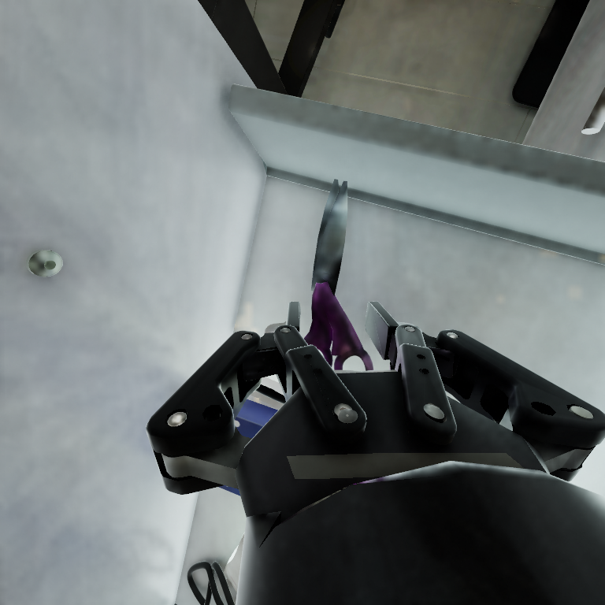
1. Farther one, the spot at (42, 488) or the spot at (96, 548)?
the spot at (96, 548)
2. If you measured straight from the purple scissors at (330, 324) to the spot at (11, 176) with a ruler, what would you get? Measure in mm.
144 millimetres
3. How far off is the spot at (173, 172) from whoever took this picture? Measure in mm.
123 millimetres
